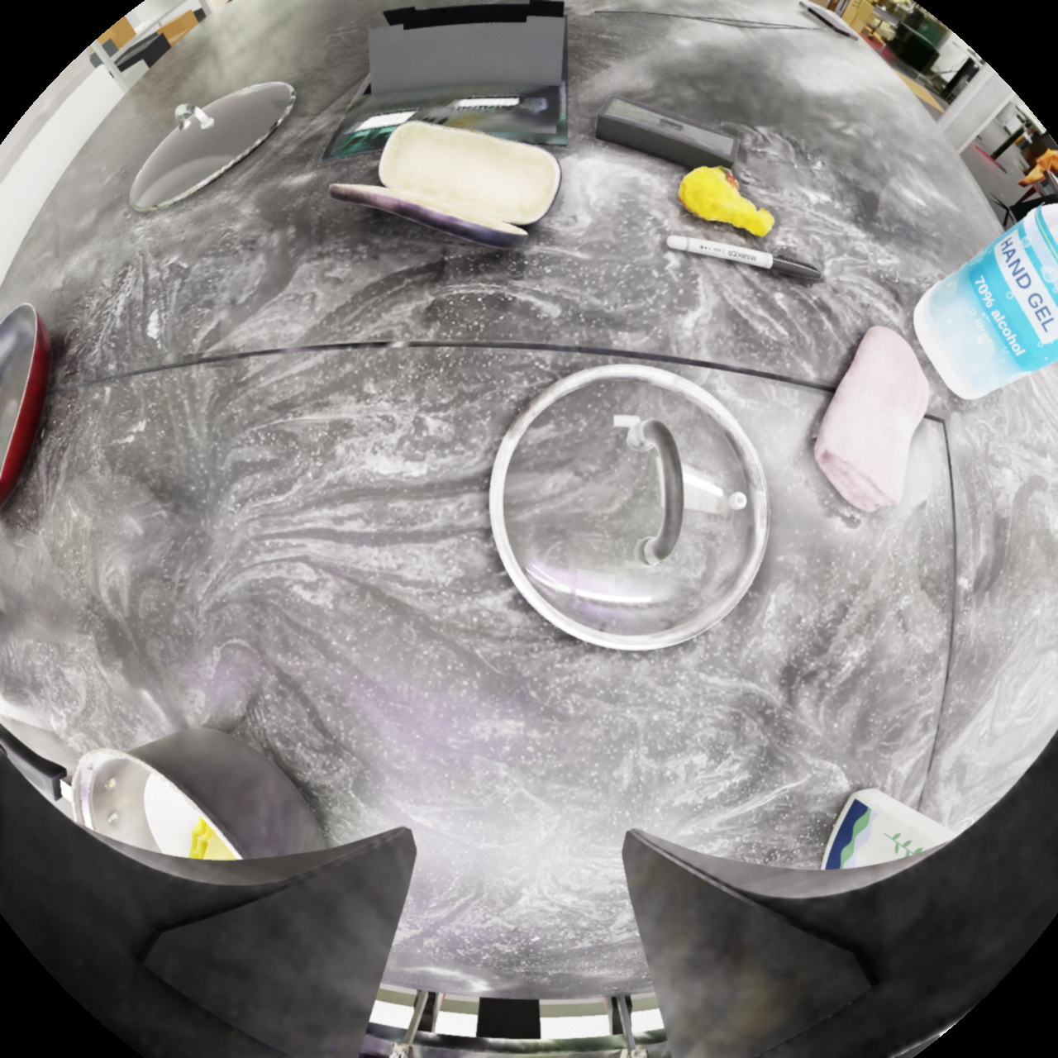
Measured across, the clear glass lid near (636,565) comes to 0.17 m.
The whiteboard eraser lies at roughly 0.27 m from the camera.
